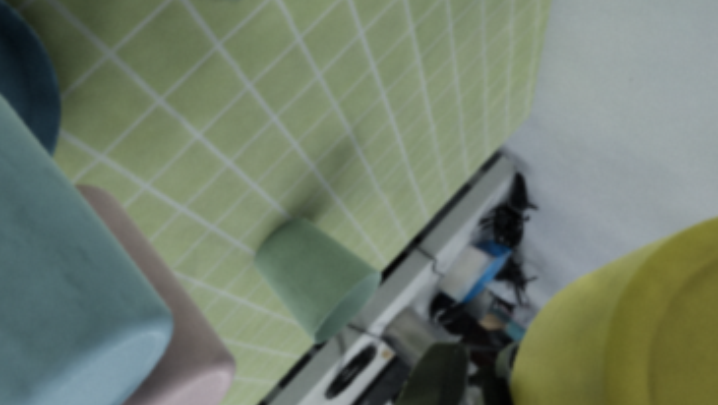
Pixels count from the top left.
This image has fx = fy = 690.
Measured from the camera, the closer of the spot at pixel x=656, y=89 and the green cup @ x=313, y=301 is the green cup @ x=313, y=301.
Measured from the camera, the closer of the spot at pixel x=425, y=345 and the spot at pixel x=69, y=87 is the spot at pixel x=69, y=87.
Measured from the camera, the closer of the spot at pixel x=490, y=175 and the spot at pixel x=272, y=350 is the spot at pixel x=272, y=350.
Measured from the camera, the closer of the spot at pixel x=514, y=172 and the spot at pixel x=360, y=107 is the spot at pixel x=360, y=107.
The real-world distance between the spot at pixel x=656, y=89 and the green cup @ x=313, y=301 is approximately 40.8 centimetres.
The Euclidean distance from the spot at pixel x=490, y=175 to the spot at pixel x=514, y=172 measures 4.2 centimetres.
